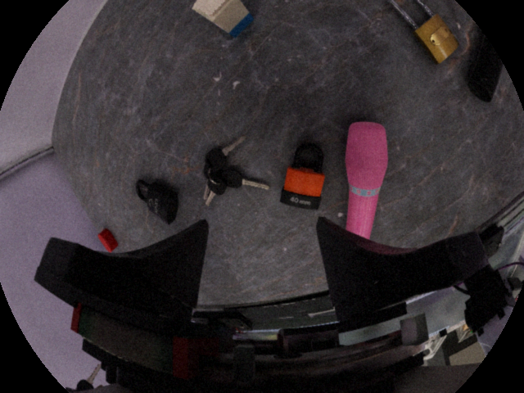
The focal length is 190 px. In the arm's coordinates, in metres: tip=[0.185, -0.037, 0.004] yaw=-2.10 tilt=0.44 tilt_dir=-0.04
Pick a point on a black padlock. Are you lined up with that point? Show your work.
Black padlock: at (166, 205)
Spot straight below the gripper: (279, 171)
Error right in the image ~ -0.158 m
Error up in the image ~ -0.046 m
Image right, in the arm's axes = (cos(yaw), sin(yaw)) = (cos(-2.10), sin(-2.10)) = (-0.505, -0.863)
Image up, in the arm's axes = (-sin(yaw), cos(yaw)) = (0.863, -0.505)
Move = error right * image right + error up * image up = -0.158 * (-0.505, -0.863) + (-0.046) * (0.863, -0.505) = (0.040, 0.160) m
New position = tip + move = (0.185, -0.037) + (0.040, 0.160) = (0.225, 0.123) m
Length of the move = sqrt(0.040**2 + 0.160**2) = 0.165 m
Lined up (within 0.02 m)? 0.165 >= 0.02, so no
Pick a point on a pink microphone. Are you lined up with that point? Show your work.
Pink microphone: at (373, 166)
Spot straight below the gripper: (279, 171)
Error right in the image ~ 0.094 m
Error up in the image ~ 0.029 m
Image right, in the arm's axes = (cos(yaw), sin(yaw)) = (cos(-2.10), sin(-2.10)) = (-0.505, -0.863)
Image up, in the arm's axes = (-sin(yaw), cos(yaw)) = (0.863, -0.505)
Move = error right * image right + error up * image up = 0.094 * (-0.505, -0.863) + 0.029 * (0.863, -0.505) = (-0.022, -0.096) m
New position = tip + move = (0.185, -0.037) + (-0.022, -0.096) = (0.163, -0.133) m
Length of the move = sqrt((-0.022)**2 + (-0.096)**2) = 0.098 m
Lined up (within 0.02 m)? 0.098 >= 0.02, so no
